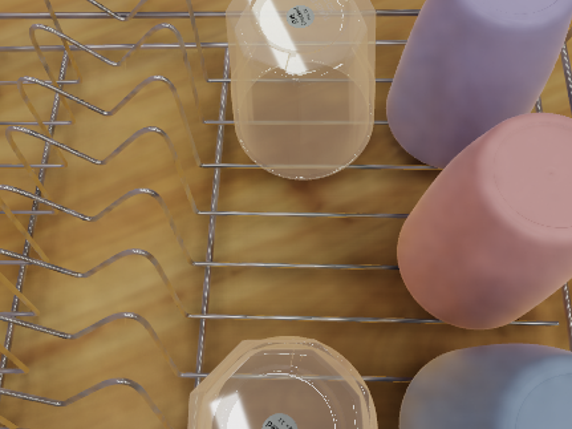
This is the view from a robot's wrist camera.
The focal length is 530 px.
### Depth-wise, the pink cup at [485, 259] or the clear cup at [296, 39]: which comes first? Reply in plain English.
For the pink cup at [485, 259] versus the clear cup at [296, 39], closer to the camera is the pink cup.

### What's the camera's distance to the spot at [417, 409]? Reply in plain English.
The range from the camera to the spot at [417, 409] is 22.8 cm.

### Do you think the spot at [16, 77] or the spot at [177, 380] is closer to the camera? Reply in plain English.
Of the two, the spot at [16, 77] and the spot at [177, 380], the one nearest the camera is the spot at [177, 380].

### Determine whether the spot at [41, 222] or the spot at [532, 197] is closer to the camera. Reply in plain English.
Of the spot at [41, 222] and the spot at [532, 197], the lower depth value goes to the spot at [532, 197].

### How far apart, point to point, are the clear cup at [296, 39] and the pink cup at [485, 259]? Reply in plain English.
A string stretched from the clear cup at [296, 39] to the pink cup at [485, 259] would measure 12.4 cm.

